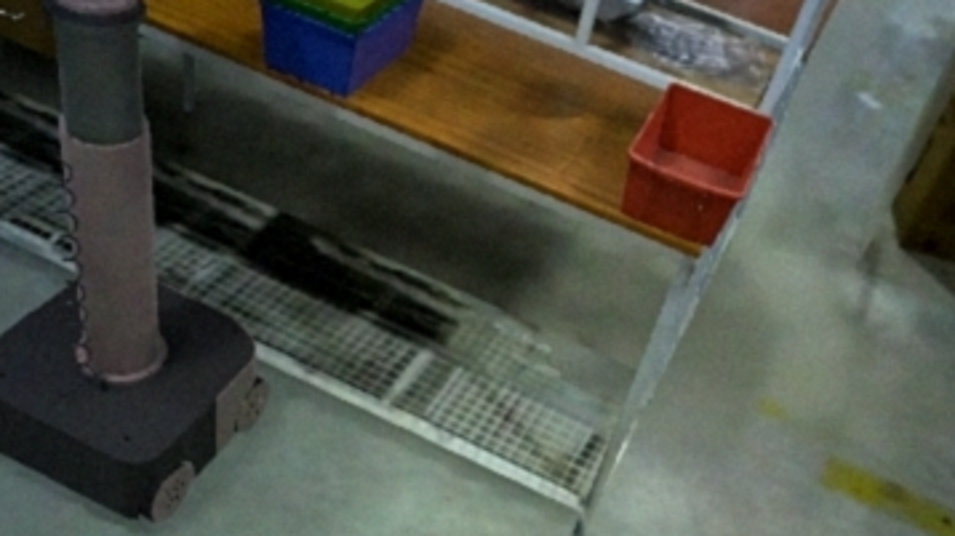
<question>I'd like the distance from the camera to the red plastic bin at pixel (670, 174). Report lengths in m. No need to be exact.</question>
<answer>1.8 m</answer>
<question>Find the true width of the red plastic bin at pixel (670, 174). Report lengths in m. No need to be exact.</question>
<answer>0.2 m</answer>
